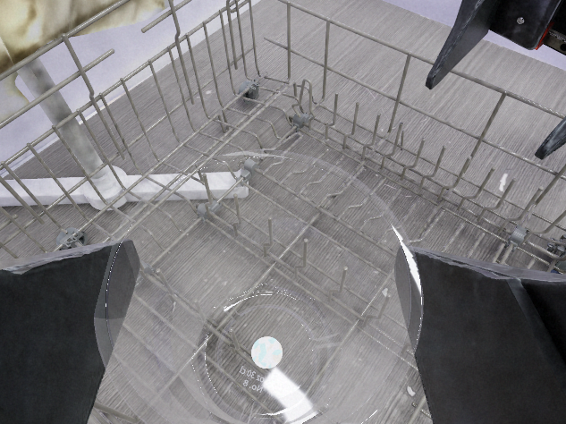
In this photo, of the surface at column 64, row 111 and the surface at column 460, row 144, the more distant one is the surface at column 460, row 144.
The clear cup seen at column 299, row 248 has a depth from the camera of 6.4 inches.
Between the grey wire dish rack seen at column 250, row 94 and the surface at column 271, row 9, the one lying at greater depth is the surface at column 271, row 9.
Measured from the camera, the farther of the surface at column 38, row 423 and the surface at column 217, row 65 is the surface at column 217, row 65.
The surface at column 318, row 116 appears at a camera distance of 25.9 inches.
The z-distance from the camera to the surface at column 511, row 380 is 2.7 inches.
